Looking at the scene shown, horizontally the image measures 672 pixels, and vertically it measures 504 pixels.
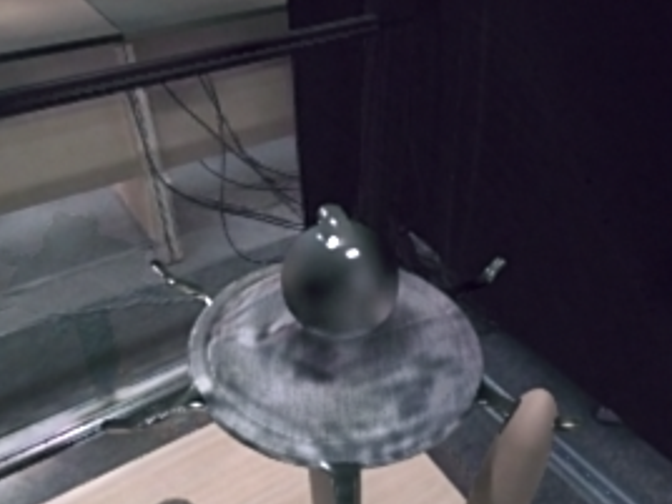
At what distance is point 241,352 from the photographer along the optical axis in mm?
157

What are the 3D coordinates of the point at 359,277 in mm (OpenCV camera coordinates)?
(6, 7, 142)

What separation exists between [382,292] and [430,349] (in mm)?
28

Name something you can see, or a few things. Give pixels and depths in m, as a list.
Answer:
- utensil stand [394, 374]: 0.151 m

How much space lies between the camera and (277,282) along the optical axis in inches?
7.24

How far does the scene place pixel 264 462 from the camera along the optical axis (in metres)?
0.574

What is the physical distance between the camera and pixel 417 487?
55.0cm

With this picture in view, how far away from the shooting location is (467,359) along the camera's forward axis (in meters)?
0.165

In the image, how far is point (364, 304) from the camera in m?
0.143

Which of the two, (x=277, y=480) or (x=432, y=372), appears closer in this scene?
(x=432, y=372)

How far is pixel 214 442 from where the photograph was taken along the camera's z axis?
594 mm

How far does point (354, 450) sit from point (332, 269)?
45 millimetres

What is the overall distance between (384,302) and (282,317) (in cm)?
3.4

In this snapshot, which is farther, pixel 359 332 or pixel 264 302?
pixel 264 302

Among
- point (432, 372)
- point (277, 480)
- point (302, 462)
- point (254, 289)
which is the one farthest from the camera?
point (277, 480)

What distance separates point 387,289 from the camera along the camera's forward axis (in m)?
0.147

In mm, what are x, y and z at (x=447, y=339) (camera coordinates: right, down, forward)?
(33, 27, 168)

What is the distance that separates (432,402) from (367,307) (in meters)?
0.032
